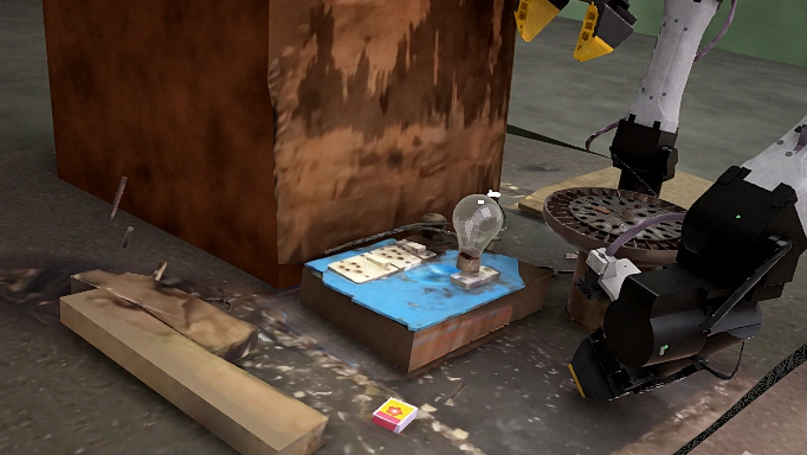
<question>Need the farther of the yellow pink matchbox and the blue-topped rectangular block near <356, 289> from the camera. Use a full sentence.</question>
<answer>Of the yellow pink matchbox and the blue-topped rectangular block near <356, 289>, the one farther from the camera is the blue-topped rectangular block.</answer>
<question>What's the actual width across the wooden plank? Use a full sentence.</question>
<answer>The width of the wooden plank is 6.3 centimetres.</answer>
